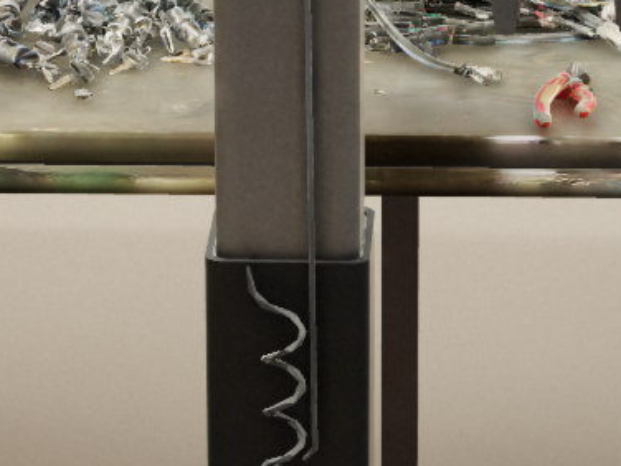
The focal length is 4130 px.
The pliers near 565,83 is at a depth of 12.9 ft.
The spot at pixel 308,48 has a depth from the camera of 11.4 ft.
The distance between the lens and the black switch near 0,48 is 13.2 ft.
